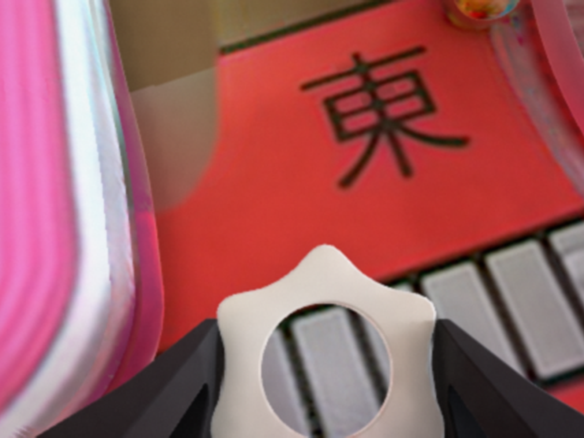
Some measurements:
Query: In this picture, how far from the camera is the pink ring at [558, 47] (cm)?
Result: 16 cm
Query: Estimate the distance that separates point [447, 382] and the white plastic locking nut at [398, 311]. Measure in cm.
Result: 2 cm
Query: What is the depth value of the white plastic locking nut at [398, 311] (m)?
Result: 0.11 m
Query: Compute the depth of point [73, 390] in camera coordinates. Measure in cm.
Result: 13 cm
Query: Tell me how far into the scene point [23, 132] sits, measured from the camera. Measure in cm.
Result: 15 cm
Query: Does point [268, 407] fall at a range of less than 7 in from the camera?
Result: yes
